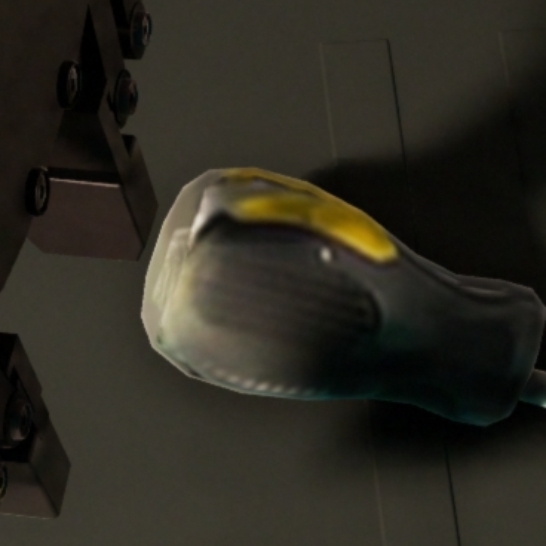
### Depth estimate for the stubby screwdriver at [235, 291], please.
(A) 43.5 cm (B) 26.4 cm
A

### Given 100 cm, is point [543, 389] nearer the camera than that?
(A) No (B) Yes
B

### What's the camera's distance to point [153, 230]?
(A) 27.4 cm (B) 9.2 cm (C) 15.9 cm (D) 47.2 cm
D

### How far does point [201, 114] lie from the point of view of this shot?
(A) 31.3 cm (B) 48.3 cm
B

